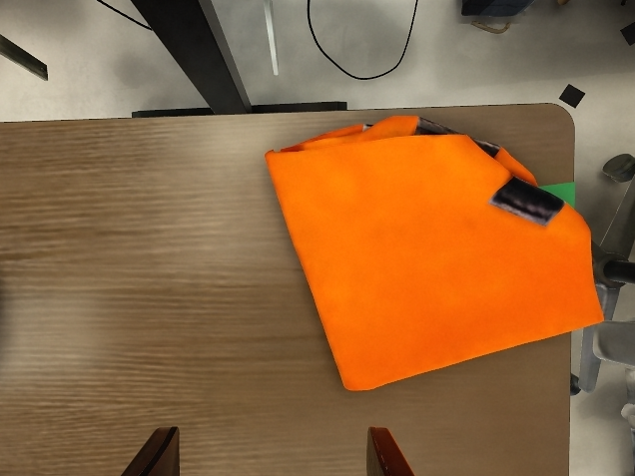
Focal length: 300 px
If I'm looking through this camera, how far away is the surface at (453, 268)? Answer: 18.3 cm
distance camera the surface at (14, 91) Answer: 80.6 cm
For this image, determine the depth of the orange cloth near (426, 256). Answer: 18.1 cm
